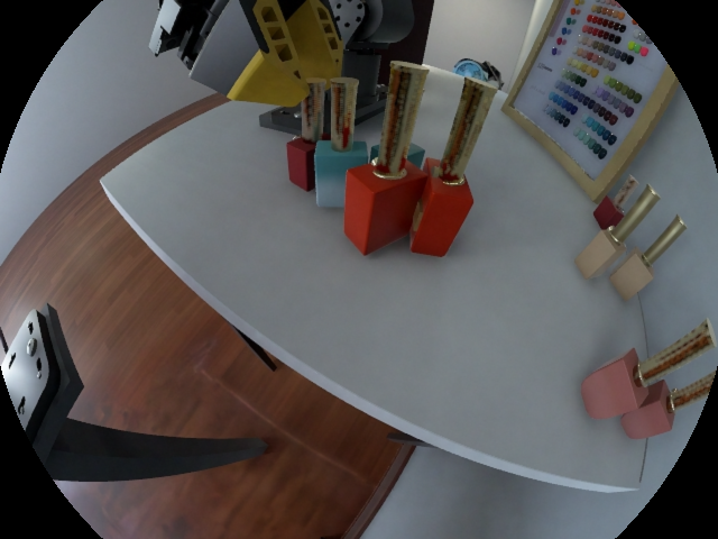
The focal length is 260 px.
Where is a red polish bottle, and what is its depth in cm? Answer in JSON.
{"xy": [378, 225], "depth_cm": 12.6}
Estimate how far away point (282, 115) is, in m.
0.209
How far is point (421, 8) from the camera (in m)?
0.285
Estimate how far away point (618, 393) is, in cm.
7.2
